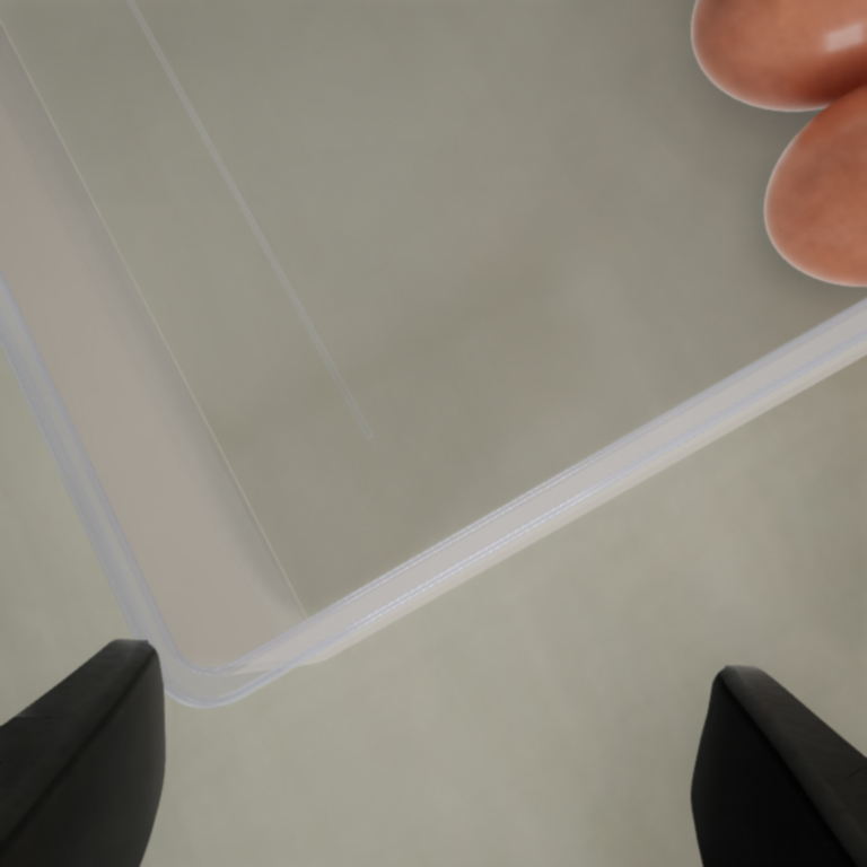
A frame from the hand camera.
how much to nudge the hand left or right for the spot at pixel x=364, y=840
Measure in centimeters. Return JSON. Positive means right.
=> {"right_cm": -1.6}
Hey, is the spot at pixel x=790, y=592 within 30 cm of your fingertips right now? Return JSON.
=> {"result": true}
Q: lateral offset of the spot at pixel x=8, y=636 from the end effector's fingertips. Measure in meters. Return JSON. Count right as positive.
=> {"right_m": -0.104}
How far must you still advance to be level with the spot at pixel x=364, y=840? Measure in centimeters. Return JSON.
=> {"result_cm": 7.2}
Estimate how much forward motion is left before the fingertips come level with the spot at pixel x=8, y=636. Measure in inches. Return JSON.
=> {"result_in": 4.0}
